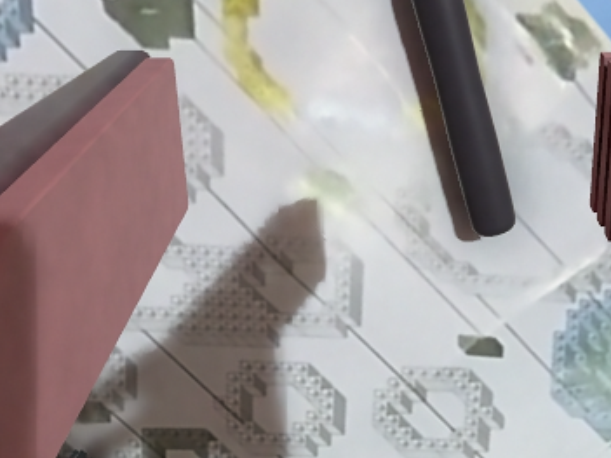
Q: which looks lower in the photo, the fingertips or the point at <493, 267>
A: the point at <493, 267>
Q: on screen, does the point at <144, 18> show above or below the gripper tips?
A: above
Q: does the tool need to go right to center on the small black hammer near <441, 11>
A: yes
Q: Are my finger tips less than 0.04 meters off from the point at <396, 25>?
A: no
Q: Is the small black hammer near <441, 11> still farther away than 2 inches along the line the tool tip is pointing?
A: yes
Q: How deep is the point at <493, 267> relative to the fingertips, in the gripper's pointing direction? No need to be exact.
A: 3 inches
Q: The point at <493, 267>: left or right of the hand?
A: right
